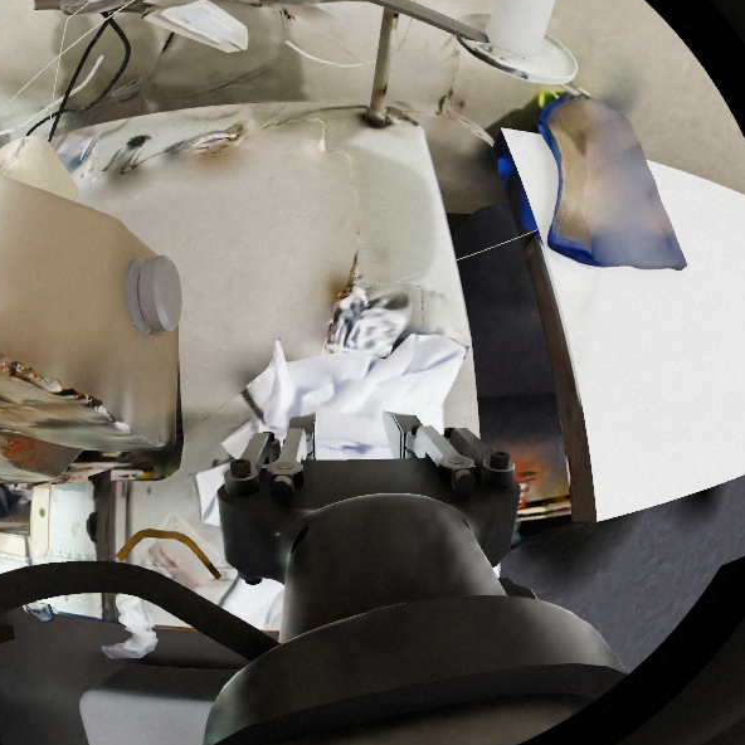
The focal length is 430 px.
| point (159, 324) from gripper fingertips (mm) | 134 |
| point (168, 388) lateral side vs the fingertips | left |
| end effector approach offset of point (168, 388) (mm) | 75 |
